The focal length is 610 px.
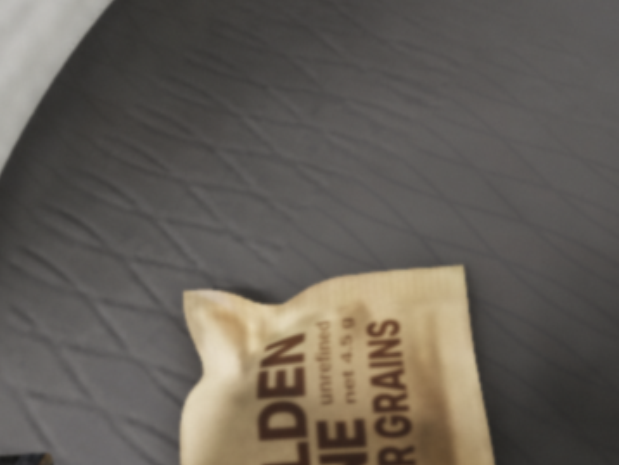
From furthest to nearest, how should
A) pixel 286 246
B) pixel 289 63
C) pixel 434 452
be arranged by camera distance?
pixel 289 63 > pixel 286 246 > pixel 434 452

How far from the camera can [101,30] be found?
0.464 ft

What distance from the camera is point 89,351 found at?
0.337 feet

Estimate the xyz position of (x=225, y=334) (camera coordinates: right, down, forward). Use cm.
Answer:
(-1.4, 1.8, 10.2)

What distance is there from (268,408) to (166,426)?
0.059 ft

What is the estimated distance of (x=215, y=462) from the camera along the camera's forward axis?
9.0 centimetres

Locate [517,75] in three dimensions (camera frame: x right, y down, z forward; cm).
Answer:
(4.5, -3.4, 14.1)

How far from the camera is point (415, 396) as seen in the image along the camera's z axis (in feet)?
0.320

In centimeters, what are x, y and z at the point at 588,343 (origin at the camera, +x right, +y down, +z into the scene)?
(4.8, 2.0, 10.9)

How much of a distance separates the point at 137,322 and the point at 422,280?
0.170 feet

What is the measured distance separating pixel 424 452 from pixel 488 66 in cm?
8.8

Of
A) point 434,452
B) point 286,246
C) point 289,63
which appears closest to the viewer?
point 434,452

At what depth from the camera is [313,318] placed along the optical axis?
10.5 centimetres

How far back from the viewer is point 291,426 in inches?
3.65

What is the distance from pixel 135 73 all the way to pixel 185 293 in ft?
0.191

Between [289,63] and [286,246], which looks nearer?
[286,246]

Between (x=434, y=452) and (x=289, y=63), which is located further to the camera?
(x=289, y=63)

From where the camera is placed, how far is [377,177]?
0.411 ft

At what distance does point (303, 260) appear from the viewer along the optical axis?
0.376 ft

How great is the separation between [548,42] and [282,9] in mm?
61

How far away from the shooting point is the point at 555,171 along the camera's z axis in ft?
0.420

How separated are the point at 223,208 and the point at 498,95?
65mm
